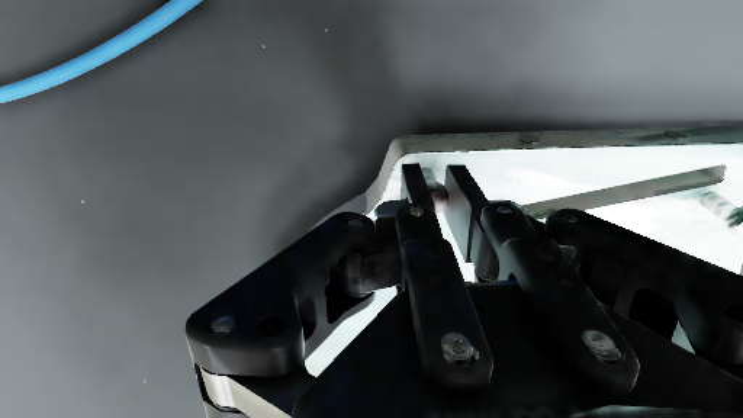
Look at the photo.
**Question:** Is the blue cable left or right of the robot hand?
**Answer:** I'm going with left.

**Question:** what depth is the blue cable at
Use cm.
**Answer:** It's about 18.2 cm away.

**Question:** Should the gripper go up or down in the onboard camera view so it's aimed squarely at the blue cable?
**Answer:** In the picture, up.

